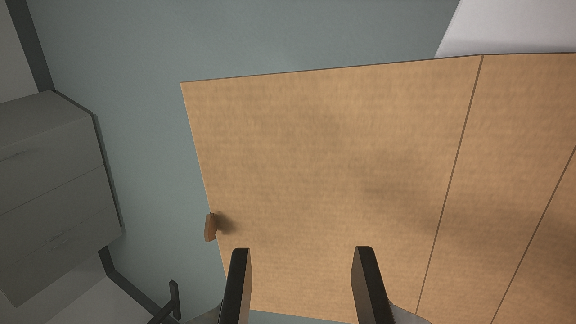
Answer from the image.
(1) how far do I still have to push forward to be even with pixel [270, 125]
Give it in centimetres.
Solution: Approximately 6.3 cm.
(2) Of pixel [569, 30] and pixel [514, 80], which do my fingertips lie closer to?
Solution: Pixel [514, 80].
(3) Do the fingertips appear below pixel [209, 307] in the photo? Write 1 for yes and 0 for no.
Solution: 0.
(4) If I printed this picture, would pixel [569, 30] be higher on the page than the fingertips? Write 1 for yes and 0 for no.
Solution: 1.
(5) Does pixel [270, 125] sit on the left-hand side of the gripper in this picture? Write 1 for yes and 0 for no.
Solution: 1
